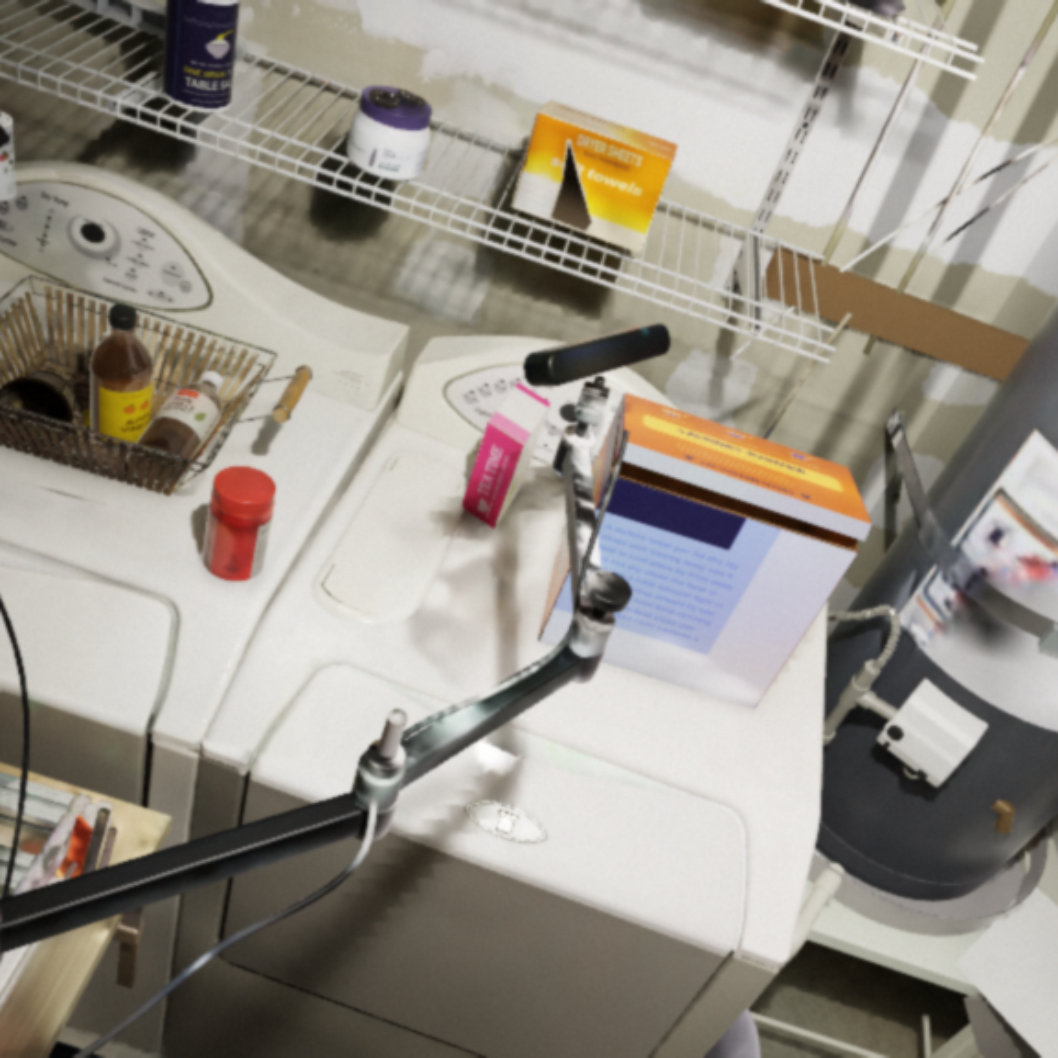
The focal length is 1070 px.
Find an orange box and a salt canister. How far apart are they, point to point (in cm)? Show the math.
Orange box: at (605, 188), depth ≈ 135.8 cm
Salt canister: at (188, 79), depth ≈ 133.7 cm
Offset in the image plane ≈ 53.6 cm
Depth offset = 135.8 - 133.7 = 2.1 cm
Straight-line distance = sqrt(offset in the image plane^2 + depth offset^2) = sqrt(53.6^2 + 2.1^2) = 53.6 cm
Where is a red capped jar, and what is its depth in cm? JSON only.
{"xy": [236, 544], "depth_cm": 117.6}
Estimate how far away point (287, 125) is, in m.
1.659
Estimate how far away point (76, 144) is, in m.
1.722
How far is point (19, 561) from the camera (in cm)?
119.2
